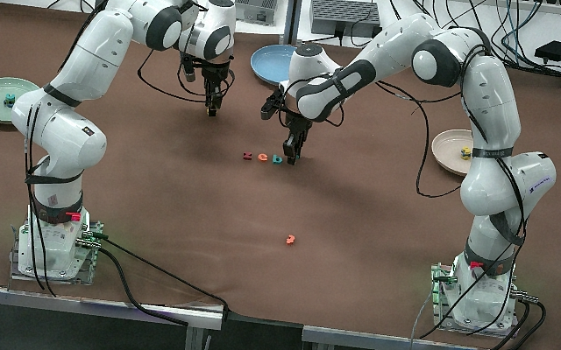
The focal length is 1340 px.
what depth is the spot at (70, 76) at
9.9 ft

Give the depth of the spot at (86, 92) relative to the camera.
9.9 ft

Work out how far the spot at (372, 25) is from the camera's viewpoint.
13.6 ft

